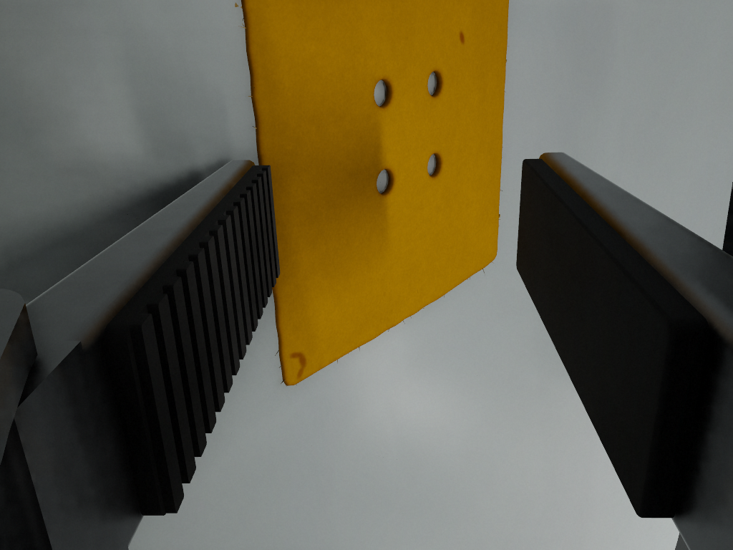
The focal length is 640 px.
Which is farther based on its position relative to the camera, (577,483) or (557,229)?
(577,483)

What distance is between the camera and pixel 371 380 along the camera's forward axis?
16.8 cm

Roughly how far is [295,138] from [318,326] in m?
0.04

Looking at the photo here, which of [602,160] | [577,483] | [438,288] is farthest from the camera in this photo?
[577,483]

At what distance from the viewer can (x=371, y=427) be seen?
17.3cm

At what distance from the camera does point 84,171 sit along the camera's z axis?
0.10 meters

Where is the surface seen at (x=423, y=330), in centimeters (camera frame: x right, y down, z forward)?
(1.6, 1.6, 18.2)

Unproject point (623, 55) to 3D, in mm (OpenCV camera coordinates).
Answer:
(102, -87, 252)

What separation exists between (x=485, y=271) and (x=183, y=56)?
125 millimetres

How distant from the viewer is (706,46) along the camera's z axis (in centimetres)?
34.0

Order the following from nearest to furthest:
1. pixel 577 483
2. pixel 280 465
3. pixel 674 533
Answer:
pixel 280 465 → pixel 577 483 → pixel 674 533

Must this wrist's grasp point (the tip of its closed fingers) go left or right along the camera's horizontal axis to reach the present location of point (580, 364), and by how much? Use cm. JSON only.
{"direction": "right", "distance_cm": 2.0}

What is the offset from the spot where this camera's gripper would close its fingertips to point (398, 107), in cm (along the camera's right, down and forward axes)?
(0.2, -2.8, 3.3)

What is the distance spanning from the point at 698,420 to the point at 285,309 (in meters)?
0.09

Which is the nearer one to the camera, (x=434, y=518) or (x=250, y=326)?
(x=250, y=326)

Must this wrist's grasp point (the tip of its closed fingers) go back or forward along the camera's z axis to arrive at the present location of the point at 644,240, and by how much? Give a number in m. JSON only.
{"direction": "back", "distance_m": 0.048}

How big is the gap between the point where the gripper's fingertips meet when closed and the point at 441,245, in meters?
0.06

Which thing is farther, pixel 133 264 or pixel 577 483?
pixel 577 483

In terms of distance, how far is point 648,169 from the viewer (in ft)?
1.02

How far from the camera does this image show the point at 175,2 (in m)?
0.10

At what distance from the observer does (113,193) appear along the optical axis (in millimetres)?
101

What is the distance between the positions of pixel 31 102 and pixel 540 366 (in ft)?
0.71

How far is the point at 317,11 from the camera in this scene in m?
0.12

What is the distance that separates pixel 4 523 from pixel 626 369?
0.05 meters

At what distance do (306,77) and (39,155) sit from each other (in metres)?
0.05

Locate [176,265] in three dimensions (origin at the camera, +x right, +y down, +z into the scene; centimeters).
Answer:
(-2.0, -0.1, 6.6)

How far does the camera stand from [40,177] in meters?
0.09
